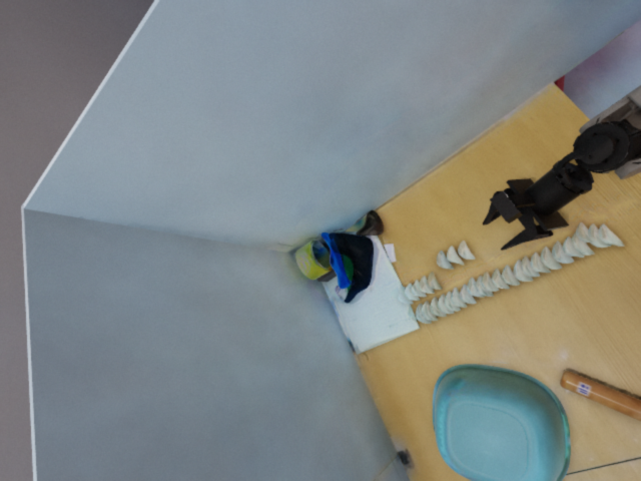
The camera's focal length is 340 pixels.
[request] Camera distance of the spot at column 201, row 458? Answer in meters.
[reply] 0.422
[request] Range to the light blue plastic bowl @ column 473, row 432? Answer in meters.
[reply] 0.575
[request] Report the depth value at the white paper sheet @ column 378, row 308. Answer in meters.
[reply] 0.800
[request] How far does the yellow green tape roll @ column 309, row 260 lie from the point of view of this shot? Answer in meters.
[reply] 0.778
[request] If you measured from the camera, would the bright blue wavy strip @ column 342, row 277 or the spot at column 632, row 84 be closer?
[reply] bright blue wavy strip @ column 342, row 277
[request] What's the camera depth reading for the brown wooden rolling pin @ column 615, row 404? Answer in meters.
[reply] 0.531
